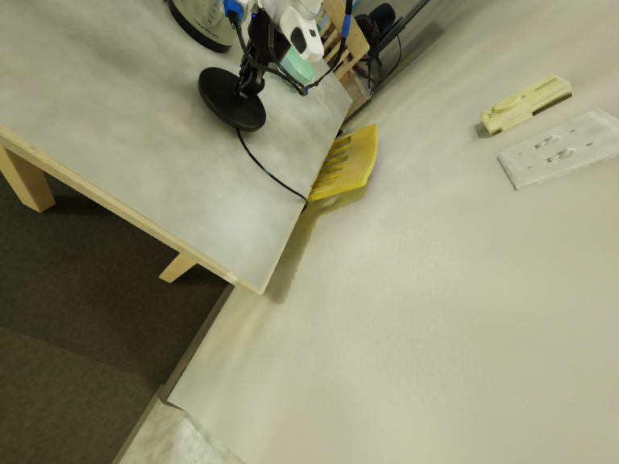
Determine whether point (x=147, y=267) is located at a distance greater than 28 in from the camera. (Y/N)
Y
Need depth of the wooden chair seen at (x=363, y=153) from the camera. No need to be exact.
29 in
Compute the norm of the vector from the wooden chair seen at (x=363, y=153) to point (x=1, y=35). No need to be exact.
30 in
